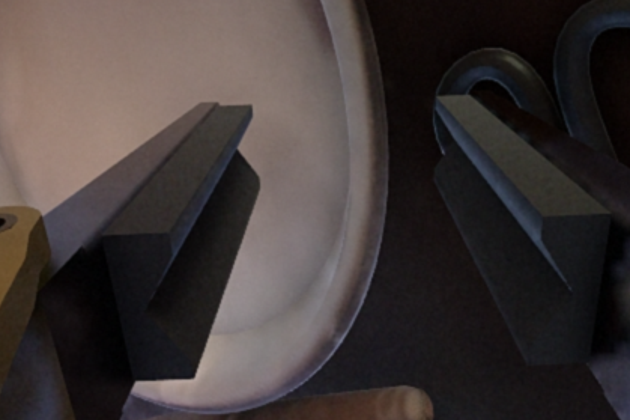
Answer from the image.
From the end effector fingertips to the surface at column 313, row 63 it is 2.4cm.
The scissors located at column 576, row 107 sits 6.6cm from the gripper's fingertips.
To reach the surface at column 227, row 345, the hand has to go left.
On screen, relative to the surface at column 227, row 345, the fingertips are higher.
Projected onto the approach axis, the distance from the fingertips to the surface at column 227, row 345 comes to 3.2cm.
